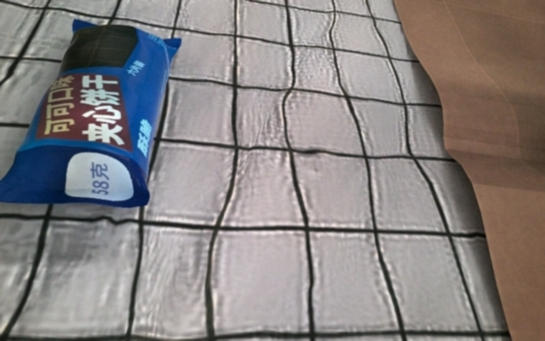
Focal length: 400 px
| farthest of the point at (80, 128) and the point at (509, 125) | point at (509, 125) |
| estimated depth of the blue snack package seen at (62, 164) (centimeters) | 14.6 |
| the blue snack package seen at (62, 164) distance from the point at (56, 123) (centimeters) | 1.7 |
| farther of the point at (496, 203) and the point at (538, 83) | point at (538, 83) |
| viewer distance to the point at (475, 53) (centimeters) | 31.0 |
